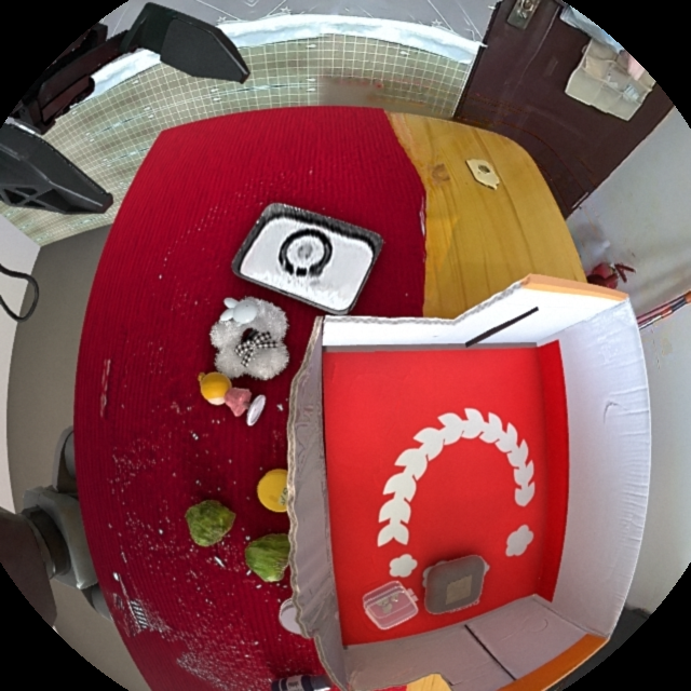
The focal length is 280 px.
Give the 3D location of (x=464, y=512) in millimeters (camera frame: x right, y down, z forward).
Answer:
(97, 135, 185)

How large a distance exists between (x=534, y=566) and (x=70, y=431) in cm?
57.6

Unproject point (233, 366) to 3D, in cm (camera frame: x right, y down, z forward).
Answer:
(-8.1, 1.5, 19.2)

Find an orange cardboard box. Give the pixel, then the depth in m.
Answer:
[436,479], 0.191 m

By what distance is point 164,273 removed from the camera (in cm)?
22.5

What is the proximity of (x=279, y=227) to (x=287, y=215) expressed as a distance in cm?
1.5

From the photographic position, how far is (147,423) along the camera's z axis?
191 millimetres

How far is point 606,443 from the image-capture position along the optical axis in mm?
139

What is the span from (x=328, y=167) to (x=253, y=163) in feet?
0.293

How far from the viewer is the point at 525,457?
7.92 inches

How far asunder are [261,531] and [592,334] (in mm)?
301

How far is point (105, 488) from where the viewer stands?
170 mm

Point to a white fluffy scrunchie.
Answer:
[235,357]

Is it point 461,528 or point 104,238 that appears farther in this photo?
point 104,238

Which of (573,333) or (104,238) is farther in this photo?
(104,238)

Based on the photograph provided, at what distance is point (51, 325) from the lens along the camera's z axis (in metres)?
0.907

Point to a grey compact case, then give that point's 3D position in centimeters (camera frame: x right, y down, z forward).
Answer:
(454, 593), at (8.5, 19.5, 14.8)

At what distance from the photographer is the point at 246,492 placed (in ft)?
0.608

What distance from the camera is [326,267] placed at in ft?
0.717
